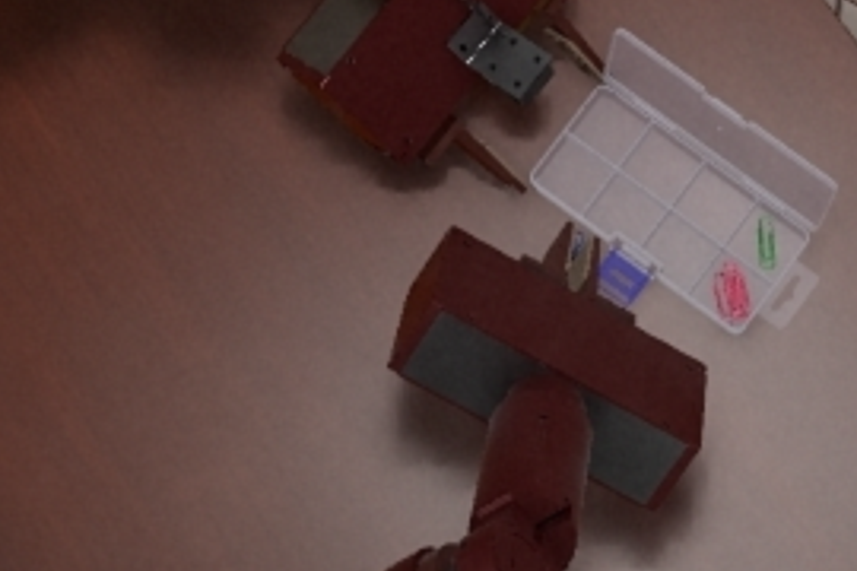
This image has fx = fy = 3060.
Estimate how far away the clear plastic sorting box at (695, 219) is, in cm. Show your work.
Actual size ~ 15.3 cm
Edges: (568, 127), (805, 298)
Apparent size = sqrt((805 - 568)**2 + (298 - 127)**2) = 292 px
Depth = focal length * actual size / apparent size = 3060 * 15.3 / 292 = 160.3 cm
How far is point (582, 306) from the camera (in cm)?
144.3
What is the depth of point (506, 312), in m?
1.40
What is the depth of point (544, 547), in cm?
128.9
